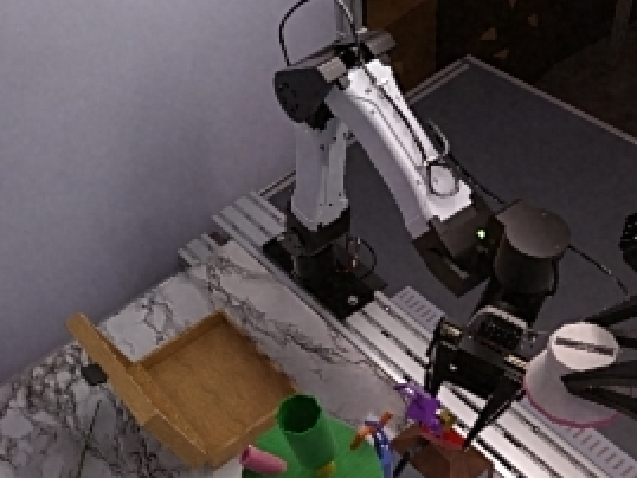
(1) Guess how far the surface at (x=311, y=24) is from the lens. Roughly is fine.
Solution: 52 inches.
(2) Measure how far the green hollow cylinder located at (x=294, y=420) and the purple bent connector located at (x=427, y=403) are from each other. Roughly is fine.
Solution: 5 inches.
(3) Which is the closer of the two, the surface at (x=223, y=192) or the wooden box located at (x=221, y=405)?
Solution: The wooden box located at (x=221, y=405).
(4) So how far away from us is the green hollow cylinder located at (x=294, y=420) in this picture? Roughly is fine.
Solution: 26 inches.
